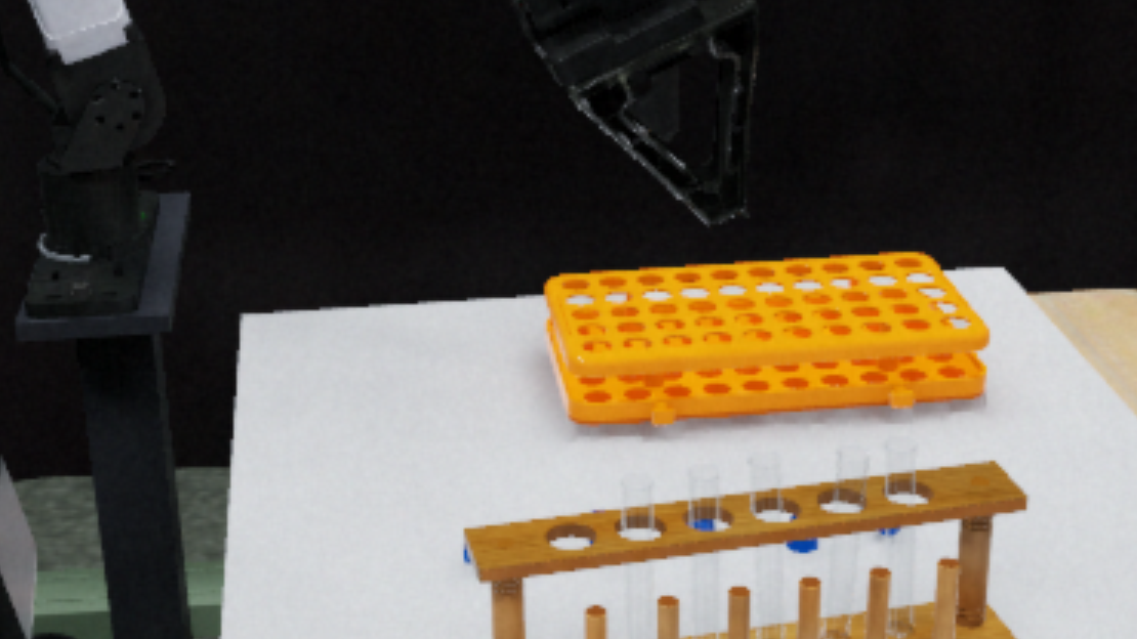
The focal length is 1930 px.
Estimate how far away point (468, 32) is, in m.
2.12
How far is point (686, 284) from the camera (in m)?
1.14
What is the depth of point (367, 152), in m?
2.15
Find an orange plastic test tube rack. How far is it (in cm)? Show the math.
Position in the image: (649, 364)
Endpoints: (547, 353), (986, 324)
Apparent size = √((986 − 547)² + (353 − 324)²) = 440 px
True size ≈ 25.1 cm
Depth = focal length × true size / apparent size = 1930 × 25.1 / 440 = 110.1 cm
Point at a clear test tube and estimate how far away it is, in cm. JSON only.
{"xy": [637, 603], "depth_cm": 81.2}
